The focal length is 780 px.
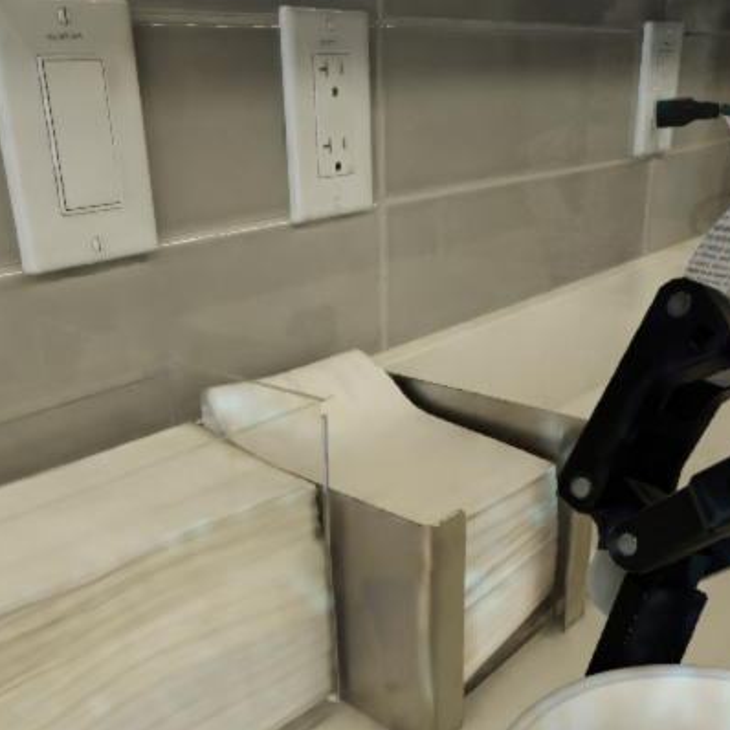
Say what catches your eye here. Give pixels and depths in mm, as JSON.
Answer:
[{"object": "napkin holder", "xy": [409, 626], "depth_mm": 322}]

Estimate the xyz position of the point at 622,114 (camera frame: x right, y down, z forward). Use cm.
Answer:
(22.6, -22.2, 74.1)

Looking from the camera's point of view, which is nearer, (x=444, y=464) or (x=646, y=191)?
(x=444, y=464)

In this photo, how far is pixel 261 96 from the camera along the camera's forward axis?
428mm

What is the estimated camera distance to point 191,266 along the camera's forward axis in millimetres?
411

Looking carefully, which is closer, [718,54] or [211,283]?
[211,283]

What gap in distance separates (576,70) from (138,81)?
0.42 metres

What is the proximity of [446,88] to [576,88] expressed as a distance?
0.18 m

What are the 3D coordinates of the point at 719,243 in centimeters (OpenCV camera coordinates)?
(32.2, -11.0, 76.5)

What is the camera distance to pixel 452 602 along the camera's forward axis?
12.72 inches

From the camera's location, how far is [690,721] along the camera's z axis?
0.18 metres

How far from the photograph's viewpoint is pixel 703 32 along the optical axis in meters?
0.84

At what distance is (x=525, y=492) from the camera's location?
388 millimetres

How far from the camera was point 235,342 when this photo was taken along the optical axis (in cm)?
44.3

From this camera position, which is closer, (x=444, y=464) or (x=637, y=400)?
(x=637, y=400)

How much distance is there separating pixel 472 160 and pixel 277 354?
0.22m

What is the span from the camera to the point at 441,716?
332mm

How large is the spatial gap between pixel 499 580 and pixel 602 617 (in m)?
0.09
